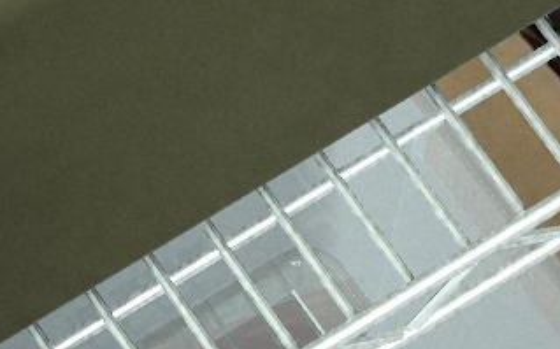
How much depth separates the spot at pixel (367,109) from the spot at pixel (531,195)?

75 cm

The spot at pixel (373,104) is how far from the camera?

119 cm

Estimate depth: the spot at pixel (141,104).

110 cm

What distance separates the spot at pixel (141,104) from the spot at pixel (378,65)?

10 cm

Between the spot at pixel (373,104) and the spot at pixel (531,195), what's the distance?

76 cm

